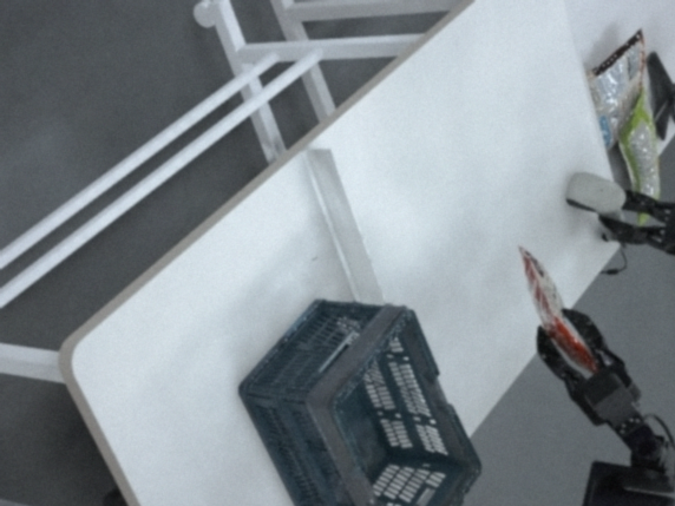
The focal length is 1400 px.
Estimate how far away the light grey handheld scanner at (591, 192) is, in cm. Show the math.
Real size ≈ 10.1 cm
Edges: (567, 185), (624, 202)
Apparent size = √((624 - 567)² + (202 - 185)²) = 59 px
Distance from the camera = focal length · real size / apparent size = 1400 · 10.1 / 59 = 239.7 cm
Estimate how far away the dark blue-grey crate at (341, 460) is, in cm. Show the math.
Real size ≈ 24.9 cm
Edges: (279, 476), (444, 394)
Apparent size = √((444 - 279)² + (476 - 394)²) = 184 px
Distance from the camera = focal length · real size / apparent size = 1400 · 24.9 / 184 = 189.5 cm
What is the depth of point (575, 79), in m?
2.447
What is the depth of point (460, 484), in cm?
195.5
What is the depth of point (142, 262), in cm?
267.8
